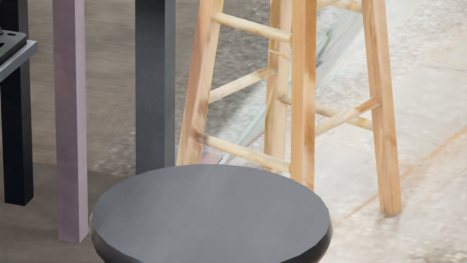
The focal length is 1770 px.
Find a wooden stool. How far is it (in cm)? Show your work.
Pixel: (283, 35)
Edges: (184, 107), (393, 107)
Span in the image = 393 - 184 = 209 px
Physical span ≈ 37.4 cm
Depth = focal length * physical span / span in the image = 1770 * 37.4 / 209 = 316.7 cm
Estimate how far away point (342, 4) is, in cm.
311.5
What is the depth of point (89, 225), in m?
2.220
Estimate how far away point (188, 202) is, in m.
2.258
